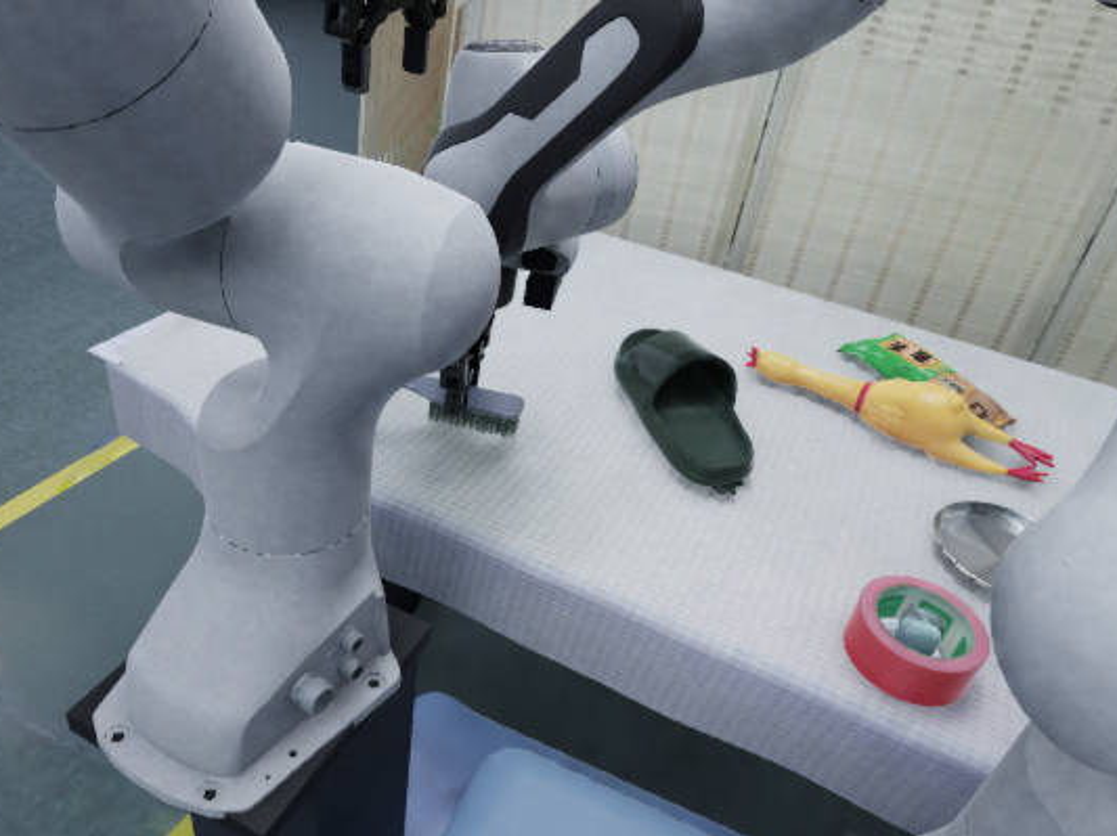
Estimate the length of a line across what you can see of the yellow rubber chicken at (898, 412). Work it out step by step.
Physical size ~ 6.6 cm
Endpoints: (887, 435), (913, 381)
Size in pixels = sqrt((913 - 887)**2 + (435 - 381)**2) = 60 px
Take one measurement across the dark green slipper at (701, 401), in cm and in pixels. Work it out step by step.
Physical size ~ 12.1 cm
Endpoints: (647, 434), (737, 380)
Size in pixels = sqrt((737 - 647)**2 + (434 - 380)**2) = 105 px
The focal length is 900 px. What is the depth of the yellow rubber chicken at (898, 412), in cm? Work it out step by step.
Depth = focal length * physical size / size in pixels = 900 * 6.6 / 60 = 99.0 cm
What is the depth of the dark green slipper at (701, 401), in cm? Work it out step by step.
Depth = focal length * physical size / size in pixels = 900 * 12.1 / 105 = 103.7 cm
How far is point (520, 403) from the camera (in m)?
0.905
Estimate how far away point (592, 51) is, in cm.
53.4
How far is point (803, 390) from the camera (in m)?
1.090
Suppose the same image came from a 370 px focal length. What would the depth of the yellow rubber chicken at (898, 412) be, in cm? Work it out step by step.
Depth = focal length * physical size / size in pixels = 370 * 6.6 / 60 = 40.7 cm
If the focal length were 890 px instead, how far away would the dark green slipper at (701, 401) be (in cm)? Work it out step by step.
Depth = focal length * physical size / size in pixels = 890 * 12.1 / 105 = 102.6 cm
